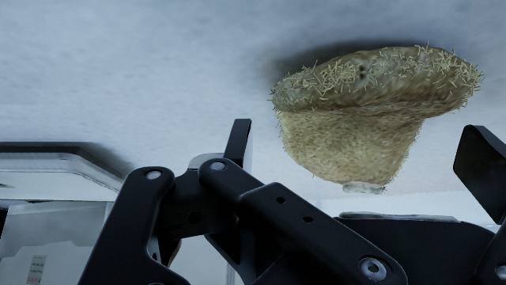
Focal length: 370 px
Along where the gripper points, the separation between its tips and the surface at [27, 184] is 70 millimeters.
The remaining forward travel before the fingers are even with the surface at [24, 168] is 45 millimeters.
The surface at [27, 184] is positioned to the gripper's left.
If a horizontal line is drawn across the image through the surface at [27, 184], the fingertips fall above it.
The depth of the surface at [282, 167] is 291 millimeters.
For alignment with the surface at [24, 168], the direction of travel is left.
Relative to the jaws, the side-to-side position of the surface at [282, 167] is 26 millimeters to the left.
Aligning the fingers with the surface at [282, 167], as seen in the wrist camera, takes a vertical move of 79 millimeters down.
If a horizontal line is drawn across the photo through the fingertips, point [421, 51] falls above it.
